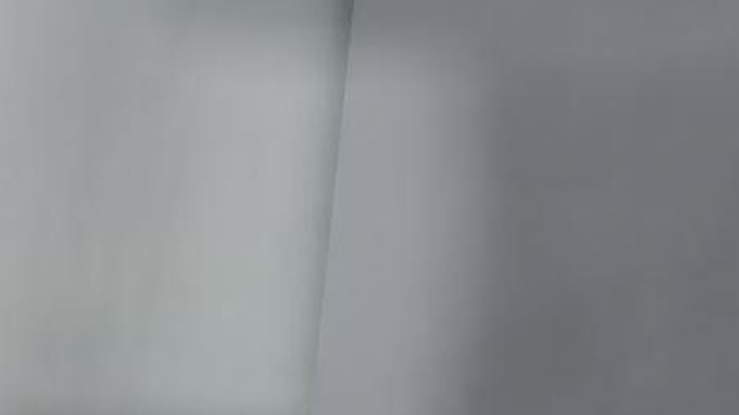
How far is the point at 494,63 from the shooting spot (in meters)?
0.08

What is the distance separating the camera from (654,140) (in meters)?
0.08

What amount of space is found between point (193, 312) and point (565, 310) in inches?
0.95

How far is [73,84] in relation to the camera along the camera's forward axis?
0.08m

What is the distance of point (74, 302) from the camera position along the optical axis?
90mm

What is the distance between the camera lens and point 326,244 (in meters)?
0.09

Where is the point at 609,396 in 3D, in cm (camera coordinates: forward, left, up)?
(8.8, -1.5, -1.2)

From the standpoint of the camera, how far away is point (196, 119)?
8.3cm

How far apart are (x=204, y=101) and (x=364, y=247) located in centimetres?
1.3

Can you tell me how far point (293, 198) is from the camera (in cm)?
8.5

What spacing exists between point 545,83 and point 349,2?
0.040 feet

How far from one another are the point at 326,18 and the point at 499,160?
0.01 m

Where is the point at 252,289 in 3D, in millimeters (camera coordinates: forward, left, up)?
(88, 8, -5)

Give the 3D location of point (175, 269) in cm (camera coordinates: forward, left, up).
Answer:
(8.8, 1.3, -0.4)

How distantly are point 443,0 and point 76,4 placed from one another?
2.2 cm

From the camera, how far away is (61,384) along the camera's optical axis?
0.09m

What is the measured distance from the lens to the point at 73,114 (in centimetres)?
8.3
